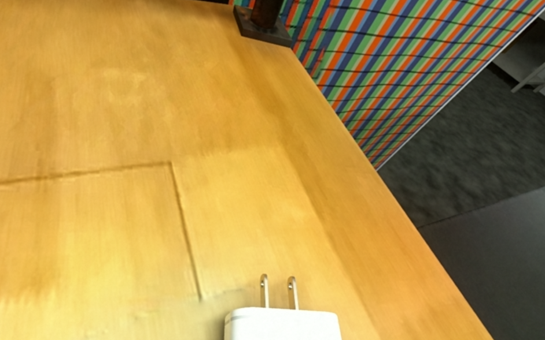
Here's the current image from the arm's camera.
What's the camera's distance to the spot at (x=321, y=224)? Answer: about 6.5 inches
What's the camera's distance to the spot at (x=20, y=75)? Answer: about 6.1 inches
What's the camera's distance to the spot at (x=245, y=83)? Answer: about 8.9 inches
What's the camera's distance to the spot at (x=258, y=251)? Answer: about 5.6 inches
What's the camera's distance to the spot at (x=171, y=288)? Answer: about 4.6 inches
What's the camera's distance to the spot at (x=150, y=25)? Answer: about 9.2 inches
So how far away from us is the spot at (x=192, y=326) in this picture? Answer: about 4.4 inches
